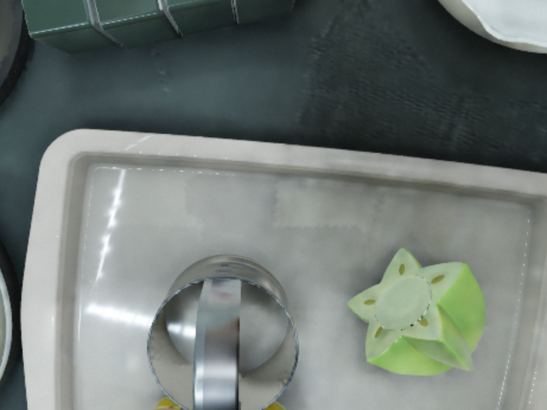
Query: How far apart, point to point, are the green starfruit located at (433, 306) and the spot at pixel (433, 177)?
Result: About 5.0 cm.
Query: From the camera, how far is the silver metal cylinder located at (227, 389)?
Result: The depth is 14.2 cm.
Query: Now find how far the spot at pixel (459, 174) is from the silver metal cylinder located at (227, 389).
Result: It's about 12.1 cm.
